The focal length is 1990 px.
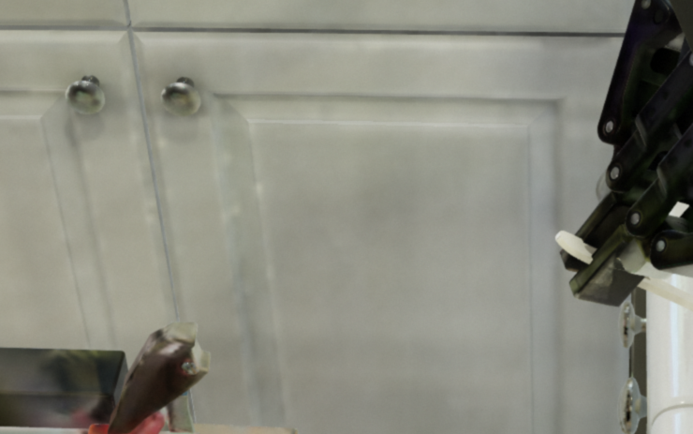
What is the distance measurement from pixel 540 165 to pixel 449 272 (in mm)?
134

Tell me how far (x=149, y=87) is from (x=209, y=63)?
56 millimetres

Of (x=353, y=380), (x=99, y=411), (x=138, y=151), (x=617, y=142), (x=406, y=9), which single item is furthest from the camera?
(x=353, y=380)

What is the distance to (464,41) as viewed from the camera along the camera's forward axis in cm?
150.8

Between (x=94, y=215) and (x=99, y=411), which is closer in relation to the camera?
(x=99, y=411)

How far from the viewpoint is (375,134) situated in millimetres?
1571

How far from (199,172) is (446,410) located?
12.72 inches

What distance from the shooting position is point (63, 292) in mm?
1719

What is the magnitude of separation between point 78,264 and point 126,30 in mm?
251

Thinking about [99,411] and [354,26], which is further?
[354,26]

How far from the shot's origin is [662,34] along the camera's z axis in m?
0.723

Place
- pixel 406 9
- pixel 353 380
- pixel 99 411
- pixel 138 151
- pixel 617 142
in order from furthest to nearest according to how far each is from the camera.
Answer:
pixel 353 380
pixel 138 151
pixel 406 9
pixel 99 411
pixel 617 142

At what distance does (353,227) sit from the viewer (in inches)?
64.32

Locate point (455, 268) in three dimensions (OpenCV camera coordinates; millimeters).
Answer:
(90, 43, 1649)

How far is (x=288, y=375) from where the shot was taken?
1749 mm

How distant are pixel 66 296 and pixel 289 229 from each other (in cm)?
21.8

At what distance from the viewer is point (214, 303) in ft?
5.594

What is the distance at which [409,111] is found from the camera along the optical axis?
5.112 feet

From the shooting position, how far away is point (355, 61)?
1.528 metres

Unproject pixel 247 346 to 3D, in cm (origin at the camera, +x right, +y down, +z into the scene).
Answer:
(-8.6, 11.3, 173.9)

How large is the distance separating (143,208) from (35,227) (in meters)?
0.099

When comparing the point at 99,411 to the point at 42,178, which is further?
the point at 42,178

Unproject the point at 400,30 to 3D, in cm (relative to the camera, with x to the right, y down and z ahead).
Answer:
(4.1, -14.2, 151.6)
